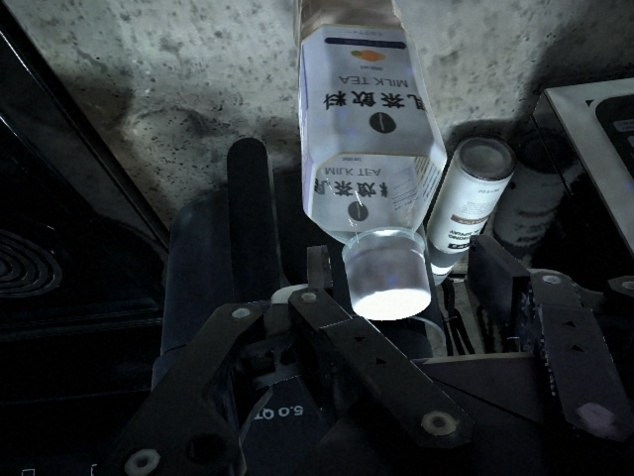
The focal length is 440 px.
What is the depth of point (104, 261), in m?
0.439
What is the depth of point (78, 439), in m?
0.451
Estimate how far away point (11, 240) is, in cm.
37.6
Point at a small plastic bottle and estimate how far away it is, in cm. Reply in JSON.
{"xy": [350, 184], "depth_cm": 17.0}
